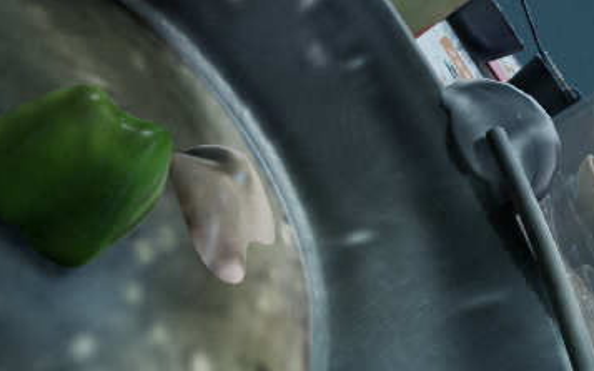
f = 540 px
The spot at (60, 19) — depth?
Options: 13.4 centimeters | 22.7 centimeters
13.4 centimeters
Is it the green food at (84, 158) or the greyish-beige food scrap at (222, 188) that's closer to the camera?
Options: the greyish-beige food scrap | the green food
the green food
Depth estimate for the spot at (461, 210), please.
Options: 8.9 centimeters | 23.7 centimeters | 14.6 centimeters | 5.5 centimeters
14.6 centimeters
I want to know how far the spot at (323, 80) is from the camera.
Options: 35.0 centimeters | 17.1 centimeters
17.1 centimeters
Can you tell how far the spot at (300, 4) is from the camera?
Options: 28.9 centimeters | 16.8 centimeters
16.8 centimeters
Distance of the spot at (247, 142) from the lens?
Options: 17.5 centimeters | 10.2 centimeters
17.5 centimeters
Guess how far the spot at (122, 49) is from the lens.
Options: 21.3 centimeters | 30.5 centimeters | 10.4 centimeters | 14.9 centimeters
14.9 centimeters
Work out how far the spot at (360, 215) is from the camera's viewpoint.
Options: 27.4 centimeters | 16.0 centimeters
16.0 centimeters
